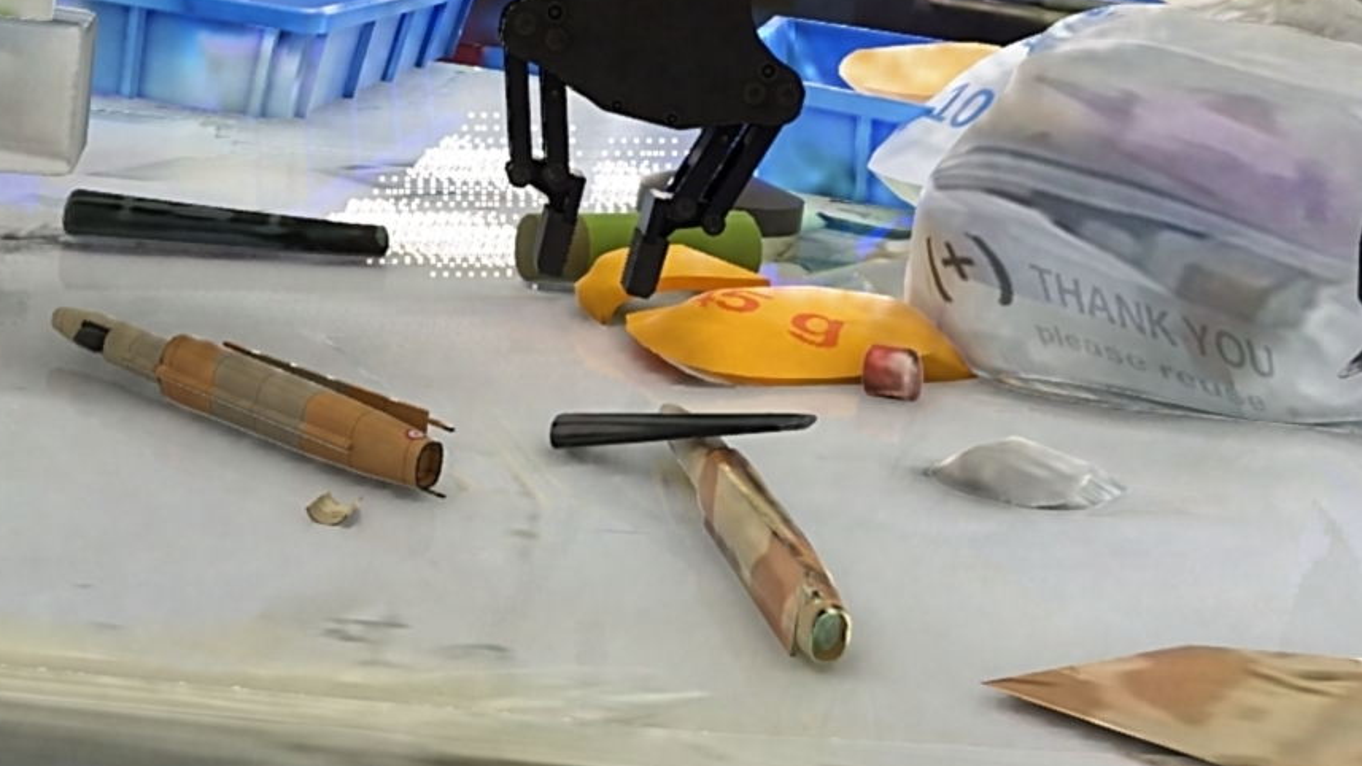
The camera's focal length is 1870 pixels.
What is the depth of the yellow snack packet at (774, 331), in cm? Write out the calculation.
True size ≈ 12.1 cm
Edges: (670, 306), (965, 379)
Size in the image = sqrt((965 - 670)^2 + (379 - 306)^2) = 304 px
Distance from the camera = focal length * true size / size in the image = 1870 * 12.1 / 304 = 74.4 cm
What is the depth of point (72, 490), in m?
0.485
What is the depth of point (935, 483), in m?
0.597
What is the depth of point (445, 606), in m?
0.447
